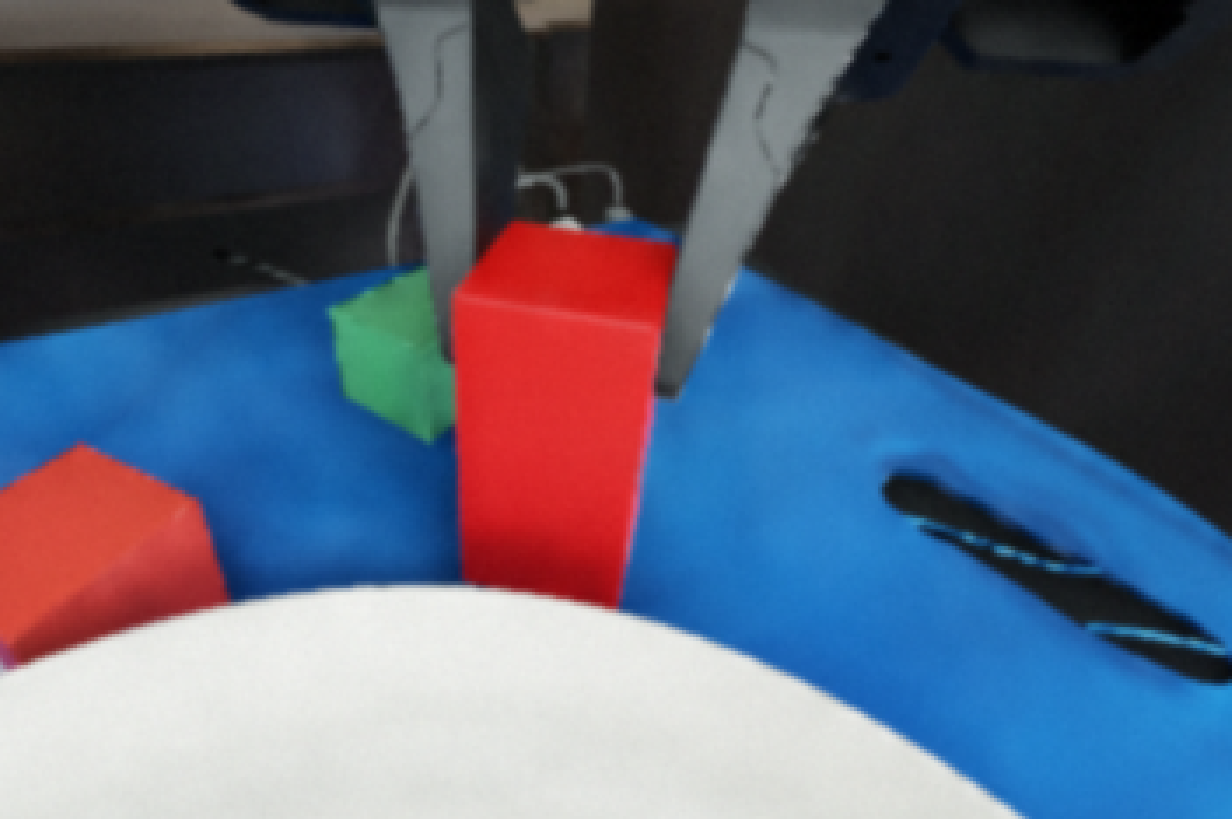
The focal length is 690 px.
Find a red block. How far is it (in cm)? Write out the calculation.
Location: (526, 453)
Edge pixels: (455, 397), (650, 427)
Span in pixels = √((650 - 455)² + (427 - 397)²) = 197 px
Actual span ≈ 3.0 cm
Distance from the camera = focal length × actual span / span in pixels = 690 × 3.0 / 197 = 10.5 cm
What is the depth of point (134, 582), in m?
0.107
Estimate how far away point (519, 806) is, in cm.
9.7
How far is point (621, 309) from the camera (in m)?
0.094
